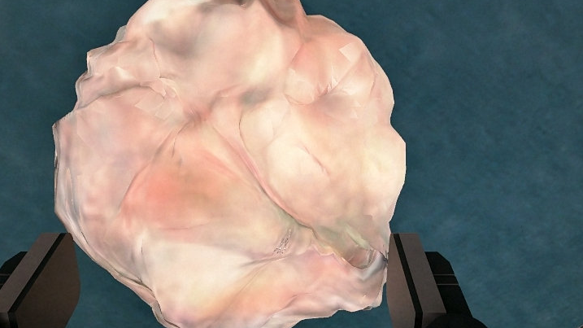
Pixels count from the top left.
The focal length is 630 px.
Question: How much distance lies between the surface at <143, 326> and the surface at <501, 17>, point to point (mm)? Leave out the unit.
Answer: 218

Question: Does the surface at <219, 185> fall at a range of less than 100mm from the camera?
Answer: no

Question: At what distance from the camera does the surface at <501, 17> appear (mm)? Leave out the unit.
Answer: 252

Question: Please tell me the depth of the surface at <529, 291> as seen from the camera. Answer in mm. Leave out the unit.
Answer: 306

